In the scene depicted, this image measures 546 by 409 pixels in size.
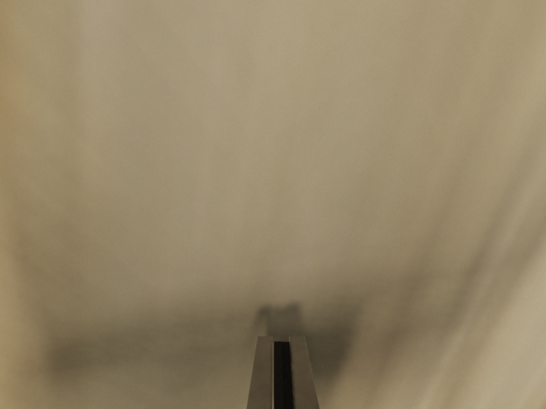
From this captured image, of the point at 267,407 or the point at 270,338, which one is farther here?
the point at 270,338

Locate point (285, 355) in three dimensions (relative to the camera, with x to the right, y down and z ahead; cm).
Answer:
(0.3, 4.1, 9.5)

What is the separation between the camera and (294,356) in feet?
0.308

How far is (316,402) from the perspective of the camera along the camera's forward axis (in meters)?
0.081

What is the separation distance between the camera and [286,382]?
0.087 metres

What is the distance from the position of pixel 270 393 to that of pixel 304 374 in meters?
0.010

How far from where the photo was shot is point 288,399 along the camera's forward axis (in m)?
0.082

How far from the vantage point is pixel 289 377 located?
0.290 ft

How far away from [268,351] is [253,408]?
1.7cm

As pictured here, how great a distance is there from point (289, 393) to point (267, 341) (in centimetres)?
1.7

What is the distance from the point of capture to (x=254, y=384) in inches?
3.36

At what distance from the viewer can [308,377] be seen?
8.7 centimetres

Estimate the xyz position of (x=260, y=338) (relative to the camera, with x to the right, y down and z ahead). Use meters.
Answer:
(-0.003, 0.038, 0.100)

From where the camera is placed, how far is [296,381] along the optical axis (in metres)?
0.086

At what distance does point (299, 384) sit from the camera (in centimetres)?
8.5

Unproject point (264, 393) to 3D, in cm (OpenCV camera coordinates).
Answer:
(-0.2, 4.5, 8.3)
